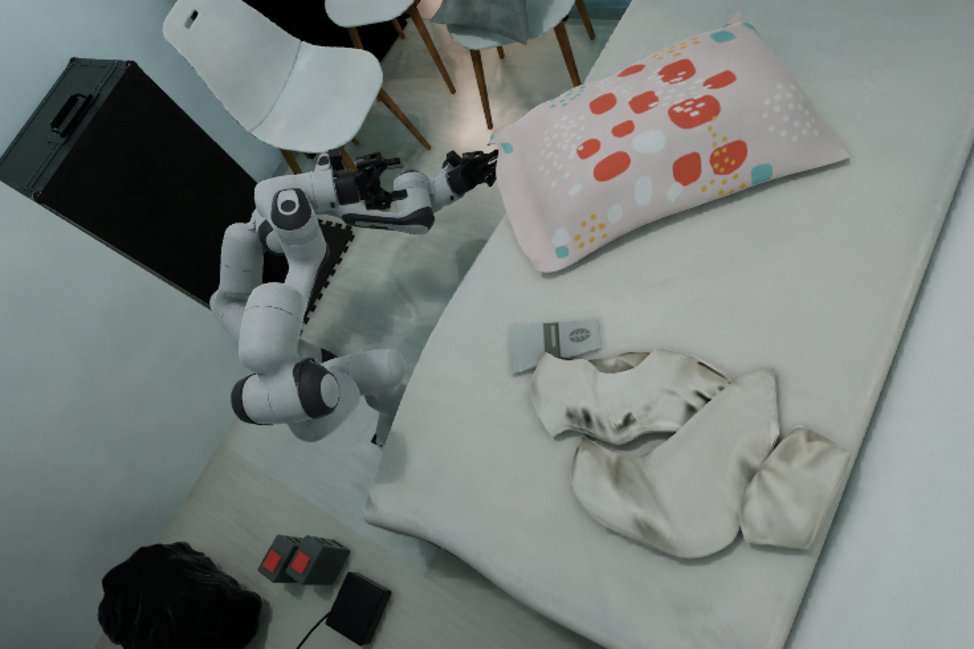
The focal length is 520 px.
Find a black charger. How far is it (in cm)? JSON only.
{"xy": [361, 605], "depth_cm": 151.4}
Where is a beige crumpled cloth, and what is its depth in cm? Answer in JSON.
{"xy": [791, 506], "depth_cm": 88.3}
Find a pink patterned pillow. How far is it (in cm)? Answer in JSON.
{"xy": [644, 122], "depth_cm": 113.9}
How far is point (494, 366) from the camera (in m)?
1.228
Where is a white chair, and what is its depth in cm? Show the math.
Position in the image: (338, 90)
Edge pixels: (250, 133), (328, 46)
Span in pixels = √((328 − 250)² + (133 − 46)²) = 117 px
Physical span ≈ 43.9 cm
Depth = focal length × physical span ÷ span in pixels = 520 × 43.9 ÷ 117 = 195.1 cm
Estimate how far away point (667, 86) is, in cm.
115.1
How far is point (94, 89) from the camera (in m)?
1.508
